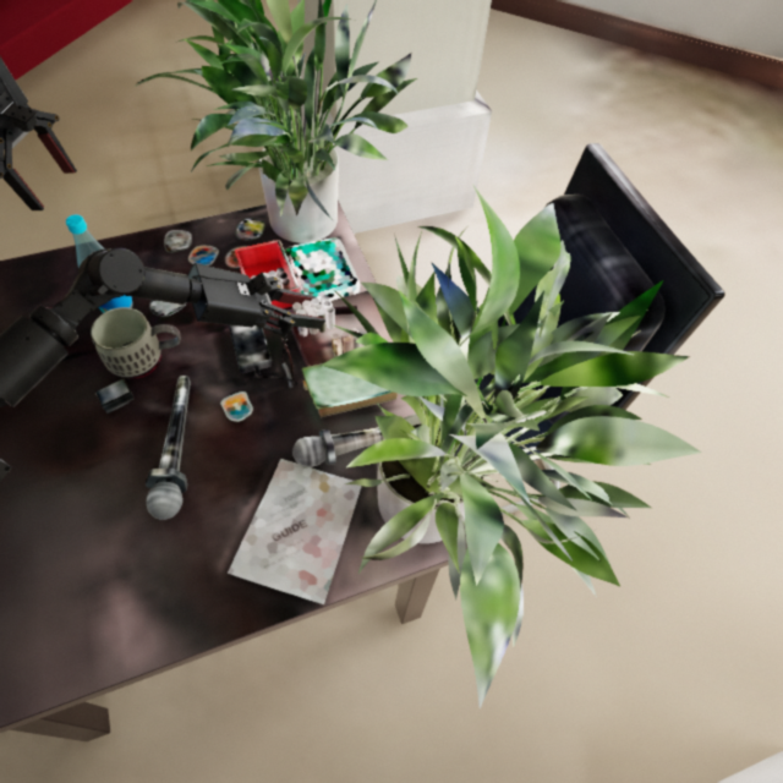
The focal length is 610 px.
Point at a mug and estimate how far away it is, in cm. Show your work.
Pixel: (126, 359)
Edge pixels: (106, 311), (156, 363)
Size in pixels = √((156 − 106)² + (363 − 311)²) = 72 px
Actual size ≈ 12.4 cm
Depth = focal length × actual size / size in pixels = 610 × 12.4 / 72 = 105.1 cm
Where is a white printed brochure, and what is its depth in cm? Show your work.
Pixel: (297, 521)
Edge pixels: (254, 516), (343, 544)
Size in pixels = √((343 − 254)² + (544 − 516)²) = 93 px
Actual size ≈ 15.2 cm
Depth = focal length × actual size / size in pixels = 610 × 15.2 / 93 = 99.7 cm
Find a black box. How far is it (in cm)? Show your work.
Pixel: (246, 355)
Edge pixels: (235, 352), (267, 344)
Size in pixels = √((267 − 235)² + (352 − 344)²) = 33 px
Actual size ≈ 6.2 cm
Depth = focal length × actual size / size in pixels = 610 × 6.2 / 33 = 114.6 cm
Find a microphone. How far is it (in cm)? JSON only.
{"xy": [169, 505], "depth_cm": 94.8}
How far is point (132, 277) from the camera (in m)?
0.810
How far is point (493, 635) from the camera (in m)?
0.605
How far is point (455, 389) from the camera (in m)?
0.643
